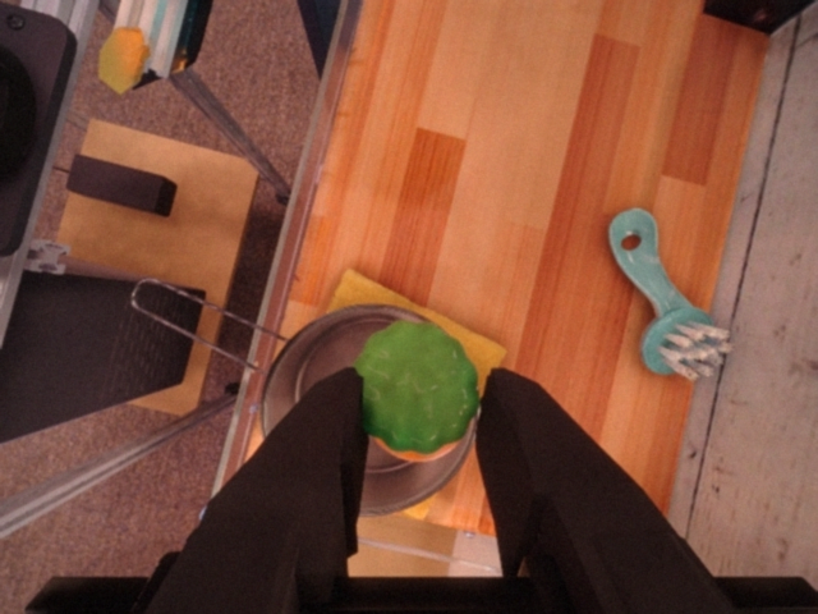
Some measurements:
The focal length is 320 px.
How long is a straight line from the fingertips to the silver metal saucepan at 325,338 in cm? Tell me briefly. 10.1 cm.
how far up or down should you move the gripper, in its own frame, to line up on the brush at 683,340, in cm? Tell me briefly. Go 2.6 cm down.
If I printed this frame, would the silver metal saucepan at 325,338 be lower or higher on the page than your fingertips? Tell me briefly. In the frame, the silver metal saucepan at 325,338 appears higher than the fingertips.
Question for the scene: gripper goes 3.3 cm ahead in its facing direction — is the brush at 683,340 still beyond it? yes
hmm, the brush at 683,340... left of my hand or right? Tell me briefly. Looks like right.
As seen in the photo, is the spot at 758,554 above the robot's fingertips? No.
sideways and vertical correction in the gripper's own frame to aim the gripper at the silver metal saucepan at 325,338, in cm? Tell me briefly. Move the gripper 4.6 cm left and 2.9 cm down.
